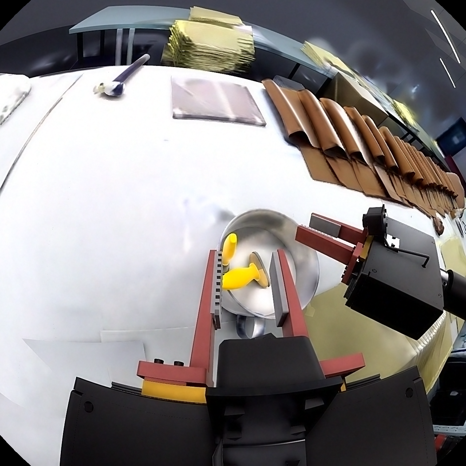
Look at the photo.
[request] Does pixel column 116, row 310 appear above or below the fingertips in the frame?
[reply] In the frame, pixel column 116, row 310 is below the fingertips.
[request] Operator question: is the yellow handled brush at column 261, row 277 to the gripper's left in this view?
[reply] No
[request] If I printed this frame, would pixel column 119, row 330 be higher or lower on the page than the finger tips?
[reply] Pixel column 119, row 330 is lower in the frame.
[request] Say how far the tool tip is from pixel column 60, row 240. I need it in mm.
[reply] Around 291 millimeters, I'd say.
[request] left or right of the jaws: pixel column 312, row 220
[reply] Right, as far as I can tell.
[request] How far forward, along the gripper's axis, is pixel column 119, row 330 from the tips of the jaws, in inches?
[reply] Still 0.2 inches.
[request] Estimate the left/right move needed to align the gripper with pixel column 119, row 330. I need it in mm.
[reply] 159 millimeters left to line up with pixel column 119, row 330.
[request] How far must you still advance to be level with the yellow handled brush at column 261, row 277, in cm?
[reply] Approx. 8.2 centimeters.
